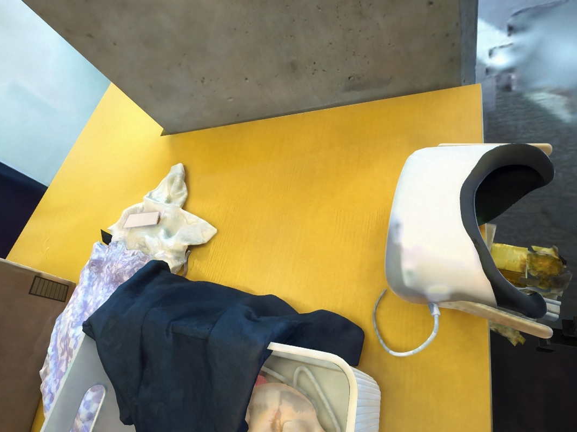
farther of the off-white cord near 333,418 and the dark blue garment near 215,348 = The off-white cord.
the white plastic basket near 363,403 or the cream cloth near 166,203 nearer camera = The white plastic basket.
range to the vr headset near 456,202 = 30.4 cm.
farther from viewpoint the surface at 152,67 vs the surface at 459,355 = The surface at 152,67.
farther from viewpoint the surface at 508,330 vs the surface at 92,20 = The surface at 508,330.
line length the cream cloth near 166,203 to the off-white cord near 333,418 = 54.0 cm.
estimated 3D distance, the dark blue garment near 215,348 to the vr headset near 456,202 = 28.3 cm.
